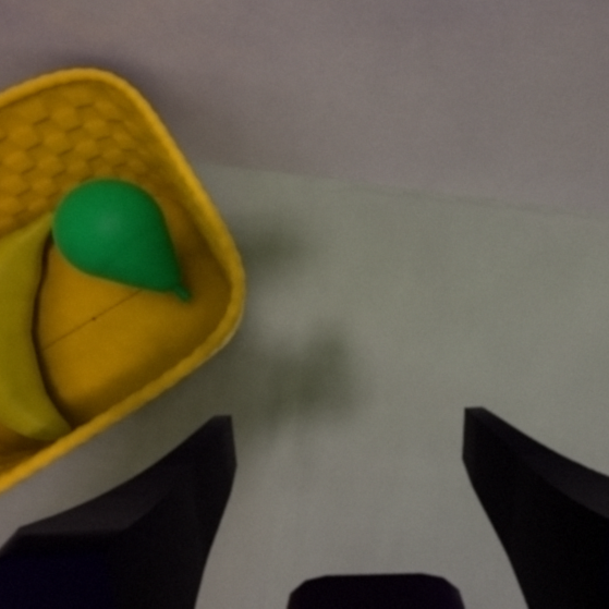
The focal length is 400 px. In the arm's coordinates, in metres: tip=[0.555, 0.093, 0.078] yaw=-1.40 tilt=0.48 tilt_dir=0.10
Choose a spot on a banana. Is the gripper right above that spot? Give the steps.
Banana: at (9, 306)
Where the gripper would land: (335, 412)
Error right in the picture ~ -0.206 m
Error up in the picture ~ 0.075 m
Picture right, in the arm's axes = (cos(yaw), sin(yaw)) = (cos(-1.40), sin(-1.40)) = (0.170, -0.985)
Picture up, in the arm's axes = (-sin(yaw), cos(yaw)) = (0.985, 0.170)
Move = error right * picture right + error up * picture up = -0.206 * (0.170, -0.985) + 0.075 * (0.985, 0.170) = (0.039, 0.216) m
Goal = tip + move = (0.555, 0.093) + (0.039, 0.216) = (0.594, 0.309) m
Distance to move = sqrt(0.039**2 + 0.216**2) = 0.219 m
Lined up (within 0.02 m)? 0.219 >= 0.02, so no
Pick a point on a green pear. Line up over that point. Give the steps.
Green pear: at (89, 222)
Where the gripper would land: (335, 412)
Error right in the picture ~ -0.138 m
Error up in the picture ~ 0.115 m
Picture right, in the arm's axes = (cos(yaw), sin(yaw)) = (cos(-1.40), sin(-1.40)) = (0.170, -0.985)
Picture up, in the arm's axes = (-sin(yaw), cos(yaw)) = (0.985, 0.170)
Move = error right * picture right + error up * picture up = -0.138 * (0.170, -0.985) + 0.115 * (0.985, 0.170) = (0.090, 0.155) m
Goal = tip + move = (0.555, 0.093) + (0.090, 0.155) = (0.645, 0.248) m
Distance to move = sqrt(0.090**2 + 0.155**2) = 0.179 m
Lined up to begin with (within 0.02 m)? 0.179 >= 0.02, so no
